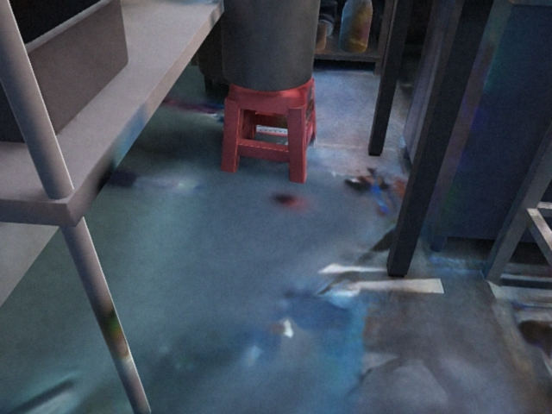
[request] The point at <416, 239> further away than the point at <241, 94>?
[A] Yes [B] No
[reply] [B]
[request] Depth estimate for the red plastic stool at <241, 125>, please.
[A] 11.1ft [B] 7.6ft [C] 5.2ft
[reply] [C]
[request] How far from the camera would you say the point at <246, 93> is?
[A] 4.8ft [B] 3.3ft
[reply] [A]
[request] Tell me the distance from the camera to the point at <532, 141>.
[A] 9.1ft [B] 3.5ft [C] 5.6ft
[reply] [B]
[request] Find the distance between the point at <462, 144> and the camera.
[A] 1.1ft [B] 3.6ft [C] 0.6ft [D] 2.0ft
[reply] [B]
